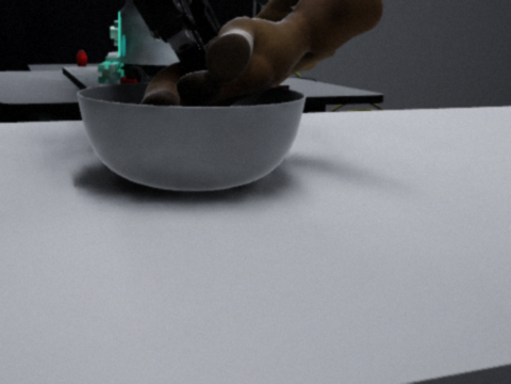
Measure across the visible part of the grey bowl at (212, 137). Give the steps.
Physical span: about 14.4 cm
Edge pixels: (86, 133), (293, 141)
Apparent span = sqrt((293 - 86)^2 + (141 - 133)^2) = 207 px
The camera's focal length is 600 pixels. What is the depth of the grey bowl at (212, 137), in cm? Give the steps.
Depth = focal length * physical span / apparent span = 600 * 14.4 / 207 = 41.7 cm
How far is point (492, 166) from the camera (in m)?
0.524
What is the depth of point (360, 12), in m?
0.458
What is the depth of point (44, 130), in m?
0.667
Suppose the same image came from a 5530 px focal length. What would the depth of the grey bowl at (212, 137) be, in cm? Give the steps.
Depth = focal length * physical span / apparent span = 5530 * 14.4 / 207 = 384.7 cm
